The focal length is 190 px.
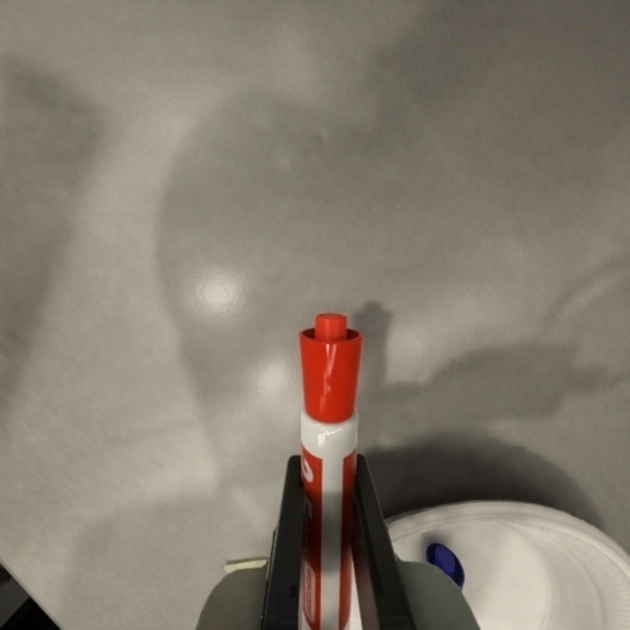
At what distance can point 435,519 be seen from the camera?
90 millimetres

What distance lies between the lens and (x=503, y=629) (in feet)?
0.433

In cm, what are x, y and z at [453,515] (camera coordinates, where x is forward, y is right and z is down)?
(9.0, 6.4, 9.3)

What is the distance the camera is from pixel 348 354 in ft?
0.160

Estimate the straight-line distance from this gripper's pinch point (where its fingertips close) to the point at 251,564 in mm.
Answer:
125

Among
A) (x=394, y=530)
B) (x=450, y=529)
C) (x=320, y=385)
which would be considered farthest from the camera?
(x=450, y=529)

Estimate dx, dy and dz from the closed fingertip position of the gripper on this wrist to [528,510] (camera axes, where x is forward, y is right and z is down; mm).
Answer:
(20, 96, 32)

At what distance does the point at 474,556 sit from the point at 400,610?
159 millimetres

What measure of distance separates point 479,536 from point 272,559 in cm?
16.1

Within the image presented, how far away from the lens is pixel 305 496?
0.192ft

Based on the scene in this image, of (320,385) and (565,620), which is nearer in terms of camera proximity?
(320,385)

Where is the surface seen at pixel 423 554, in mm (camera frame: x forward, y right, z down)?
(123, 69, 153)

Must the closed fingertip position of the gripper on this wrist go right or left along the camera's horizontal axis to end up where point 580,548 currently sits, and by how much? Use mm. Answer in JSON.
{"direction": "right", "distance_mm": 133}

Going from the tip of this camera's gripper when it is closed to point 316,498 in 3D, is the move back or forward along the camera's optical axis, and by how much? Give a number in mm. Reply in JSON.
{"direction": "back", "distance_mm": 16}

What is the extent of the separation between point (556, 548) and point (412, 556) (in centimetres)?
7.9

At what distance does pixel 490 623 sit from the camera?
0.430 ft

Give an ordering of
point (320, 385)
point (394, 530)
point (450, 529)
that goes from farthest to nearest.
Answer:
point (450, 529), point (394, 530), point (320, 385)

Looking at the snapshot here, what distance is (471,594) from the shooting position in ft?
0.419

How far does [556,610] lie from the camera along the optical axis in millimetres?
127

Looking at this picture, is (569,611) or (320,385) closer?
(320,385)

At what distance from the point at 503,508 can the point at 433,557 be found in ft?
0.224

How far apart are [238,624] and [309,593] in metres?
0.042

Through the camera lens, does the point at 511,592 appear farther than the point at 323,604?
Yes

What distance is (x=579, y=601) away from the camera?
119 millimetres

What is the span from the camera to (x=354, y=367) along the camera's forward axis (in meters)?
0.051

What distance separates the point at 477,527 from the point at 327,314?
0.578ft

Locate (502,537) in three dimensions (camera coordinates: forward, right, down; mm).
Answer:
(122, 118, 140)
